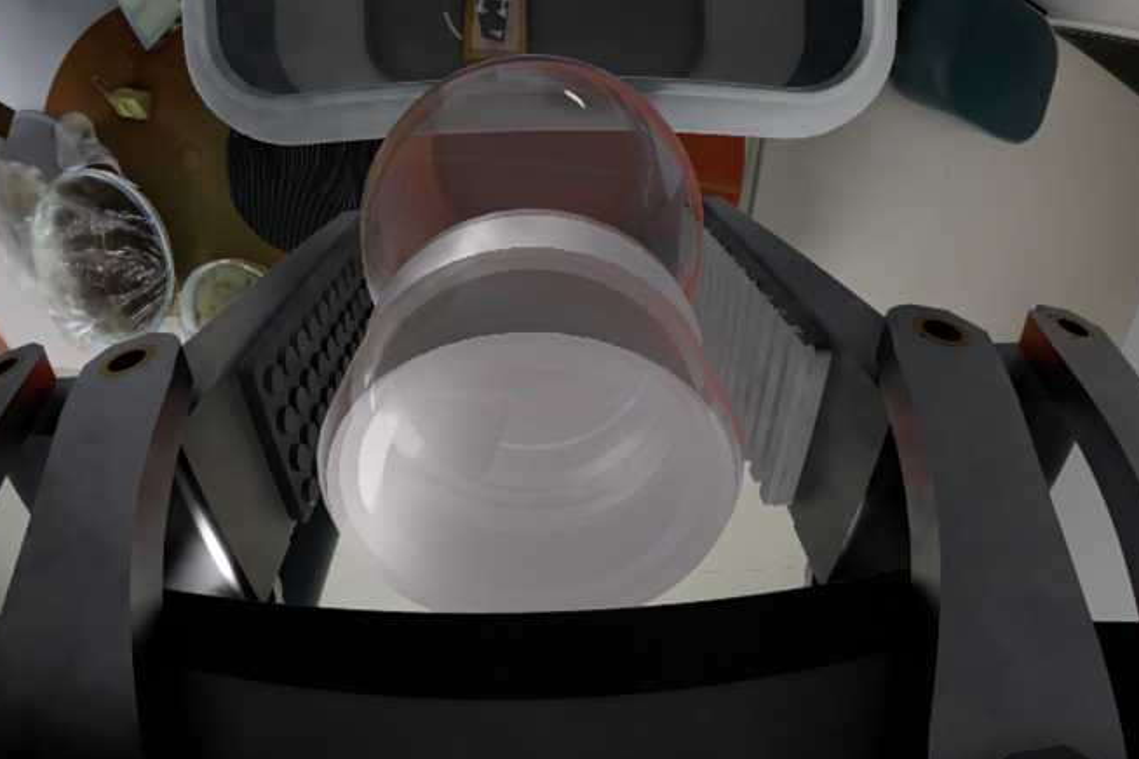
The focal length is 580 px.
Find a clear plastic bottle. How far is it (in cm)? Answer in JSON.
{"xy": [561, 436], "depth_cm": 3.5}
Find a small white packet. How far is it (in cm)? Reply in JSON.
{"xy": [490, 9], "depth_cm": 35.8}
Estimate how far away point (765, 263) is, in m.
0.07
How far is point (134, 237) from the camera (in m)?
0.40
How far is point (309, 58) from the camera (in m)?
0.28
